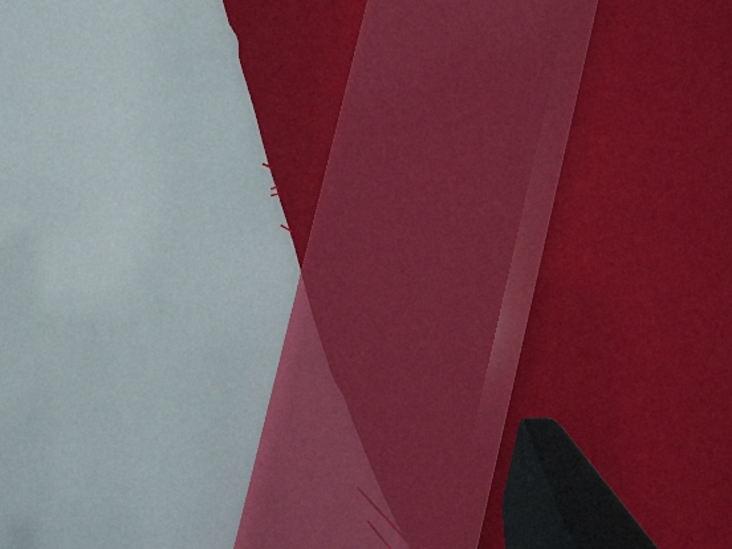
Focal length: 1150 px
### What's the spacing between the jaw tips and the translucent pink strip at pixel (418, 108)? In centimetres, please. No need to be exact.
8

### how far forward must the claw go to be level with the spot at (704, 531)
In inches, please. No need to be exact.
1

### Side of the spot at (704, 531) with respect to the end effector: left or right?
right

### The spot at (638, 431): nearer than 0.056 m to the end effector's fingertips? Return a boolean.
False

